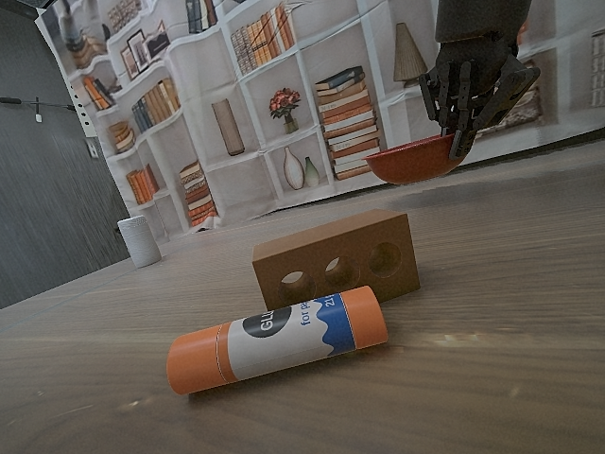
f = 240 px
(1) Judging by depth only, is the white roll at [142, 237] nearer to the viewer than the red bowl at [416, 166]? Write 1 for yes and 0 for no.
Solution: 0
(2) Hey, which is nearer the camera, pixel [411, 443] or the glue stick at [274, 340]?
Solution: Pixel [411, 443]
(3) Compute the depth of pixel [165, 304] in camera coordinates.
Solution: About 0.253 meters
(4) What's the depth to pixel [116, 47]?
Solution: About 0.782 meters
